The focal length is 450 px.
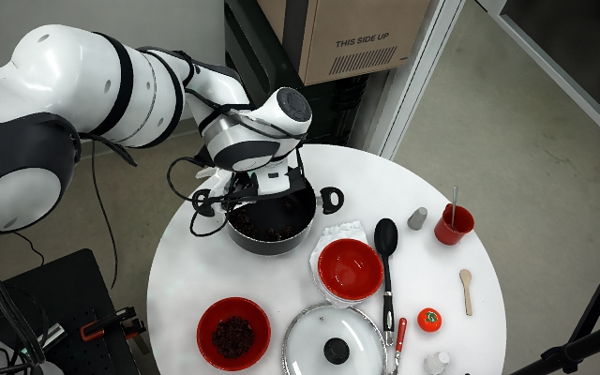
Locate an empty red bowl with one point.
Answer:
(356,279)

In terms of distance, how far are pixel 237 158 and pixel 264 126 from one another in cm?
6.7

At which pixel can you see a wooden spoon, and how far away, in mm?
[465, 278], 1210 mm

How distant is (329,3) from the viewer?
106.7 cm

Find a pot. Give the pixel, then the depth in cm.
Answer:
(272, 218), 124.8 cm

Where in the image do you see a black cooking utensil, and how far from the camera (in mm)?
(388, 236), 1247 mm

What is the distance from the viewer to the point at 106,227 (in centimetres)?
195.1

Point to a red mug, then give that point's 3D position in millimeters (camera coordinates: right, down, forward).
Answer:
[461,221], at (452, 96, 1268)

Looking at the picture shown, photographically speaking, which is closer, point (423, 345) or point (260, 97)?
point (423, 345)

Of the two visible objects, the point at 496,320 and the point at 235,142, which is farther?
the point at 496,320

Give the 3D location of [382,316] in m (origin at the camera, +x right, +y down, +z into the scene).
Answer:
(0.204, 0.317, 1.116)

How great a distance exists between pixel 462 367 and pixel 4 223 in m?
1.027

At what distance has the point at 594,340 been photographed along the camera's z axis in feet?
2.192

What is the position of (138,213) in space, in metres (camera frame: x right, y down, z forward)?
(-0.714, 0.114, 2.006)

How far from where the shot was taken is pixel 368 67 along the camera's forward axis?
1.310 metres

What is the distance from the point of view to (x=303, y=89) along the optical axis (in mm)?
1423

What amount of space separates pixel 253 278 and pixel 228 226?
0.485 ft

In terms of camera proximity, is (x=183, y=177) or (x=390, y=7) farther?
(x=183, y=177)

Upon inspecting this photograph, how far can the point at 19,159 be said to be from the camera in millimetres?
359

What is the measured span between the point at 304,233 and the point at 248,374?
0.352 m

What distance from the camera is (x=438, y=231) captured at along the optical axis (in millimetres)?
1253

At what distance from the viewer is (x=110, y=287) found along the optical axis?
180.6cm
